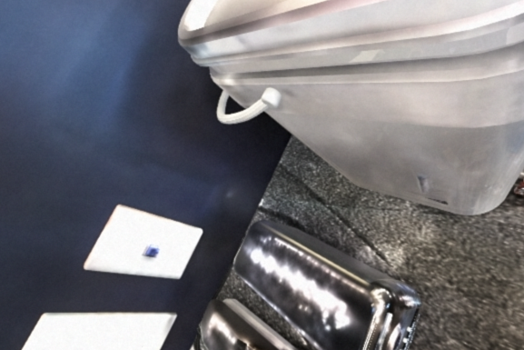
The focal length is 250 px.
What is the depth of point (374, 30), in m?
0.074
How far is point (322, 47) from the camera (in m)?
0.089
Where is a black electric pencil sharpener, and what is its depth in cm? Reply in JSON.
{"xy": [352, 298], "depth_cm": 17.7}
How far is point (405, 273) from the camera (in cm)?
25.3
